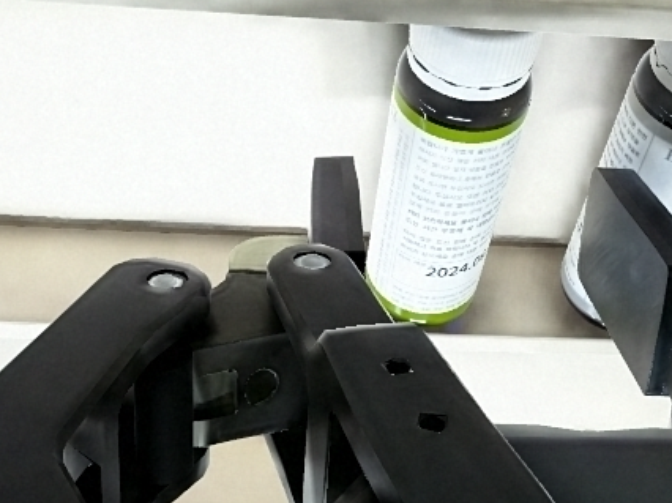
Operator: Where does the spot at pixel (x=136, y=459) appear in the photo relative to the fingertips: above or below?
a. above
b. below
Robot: b.
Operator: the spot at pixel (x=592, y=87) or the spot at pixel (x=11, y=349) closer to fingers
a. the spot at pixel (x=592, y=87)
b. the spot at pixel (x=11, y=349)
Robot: a.
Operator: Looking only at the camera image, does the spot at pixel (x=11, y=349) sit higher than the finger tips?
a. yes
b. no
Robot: b.
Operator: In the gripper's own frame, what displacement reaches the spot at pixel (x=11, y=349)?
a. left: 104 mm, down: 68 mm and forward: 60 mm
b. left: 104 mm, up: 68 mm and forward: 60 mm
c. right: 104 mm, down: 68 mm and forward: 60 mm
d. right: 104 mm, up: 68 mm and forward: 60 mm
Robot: a.
